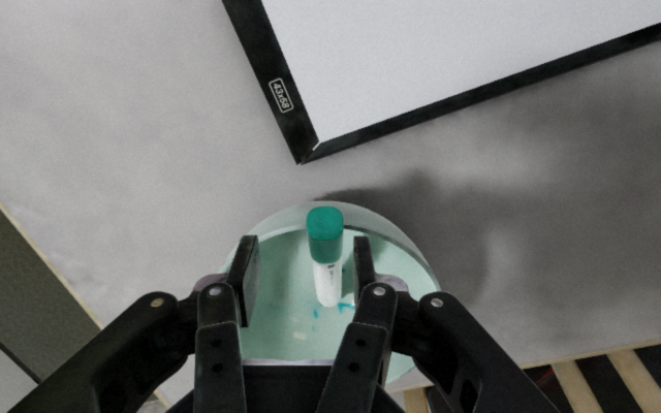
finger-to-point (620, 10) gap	0.214 meters
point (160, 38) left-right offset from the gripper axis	Left by 0.092 meters
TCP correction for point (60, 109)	Left by 0.167 meters, up by 0.040 meters
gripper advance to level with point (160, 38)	0.106 meters
